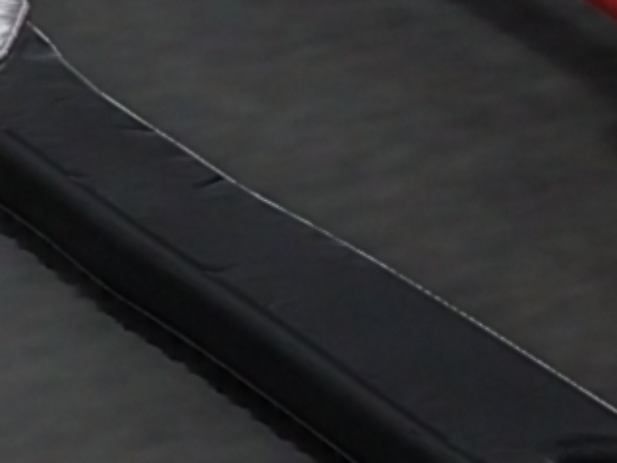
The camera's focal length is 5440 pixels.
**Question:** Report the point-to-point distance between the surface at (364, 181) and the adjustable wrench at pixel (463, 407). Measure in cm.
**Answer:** ~6.4 cm.

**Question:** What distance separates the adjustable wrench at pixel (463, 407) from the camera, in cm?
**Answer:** ~50.9 cm.

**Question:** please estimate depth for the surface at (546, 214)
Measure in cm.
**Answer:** ~56.7 cm.

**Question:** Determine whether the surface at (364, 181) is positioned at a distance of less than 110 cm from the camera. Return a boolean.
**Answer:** True

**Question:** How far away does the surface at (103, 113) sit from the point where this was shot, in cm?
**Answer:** ~55.0 cm.

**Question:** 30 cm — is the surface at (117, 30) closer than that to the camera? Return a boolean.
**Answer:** False

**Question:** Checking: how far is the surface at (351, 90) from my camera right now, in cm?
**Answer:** ~58.6 cm.

